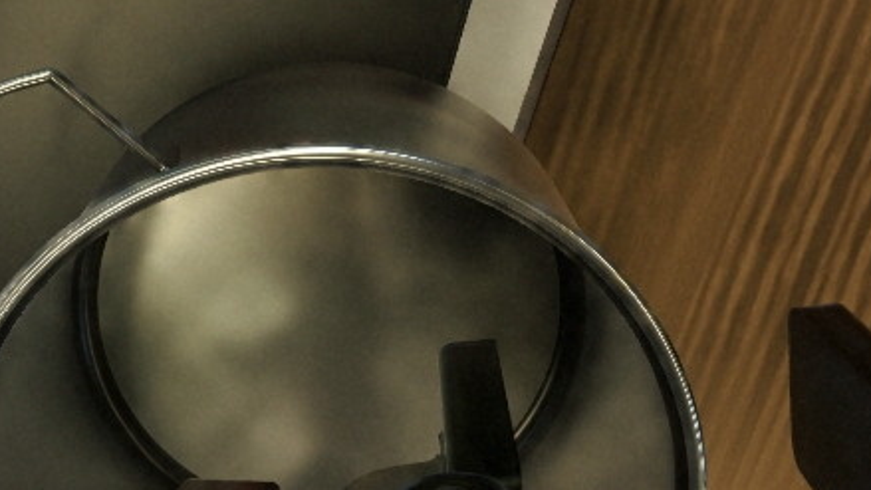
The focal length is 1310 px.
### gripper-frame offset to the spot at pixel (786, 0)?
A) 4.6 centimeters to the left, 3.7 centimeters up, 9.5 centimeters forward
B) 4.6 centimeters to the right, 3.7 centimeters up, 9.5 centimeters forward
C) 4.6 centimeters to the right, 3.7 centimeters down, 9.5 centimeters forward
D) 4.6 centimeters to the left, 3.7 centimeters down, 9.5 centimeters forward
B) 4.6 centimeters to the right, 3.7 centimeters up, 9.5 centimeters forward

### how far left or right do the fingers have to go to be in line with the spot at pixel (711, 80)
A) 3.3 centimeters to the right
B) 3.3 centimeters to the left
A) 3.3 centimeters to the right

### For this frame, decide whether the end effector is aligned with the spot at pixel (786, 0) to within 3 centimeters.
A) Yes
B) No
B) No

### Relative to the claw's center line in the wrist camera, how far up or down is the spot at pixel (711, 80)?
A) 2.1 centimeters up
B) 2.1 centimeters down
A) 2.1 centimeters up

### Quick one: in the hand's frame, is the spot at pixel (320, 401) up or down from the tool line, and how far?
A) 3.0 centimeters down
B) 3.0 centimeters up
A) 3.0 centimeters down

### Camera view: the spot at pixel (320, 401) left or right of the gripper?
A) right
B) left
B) left

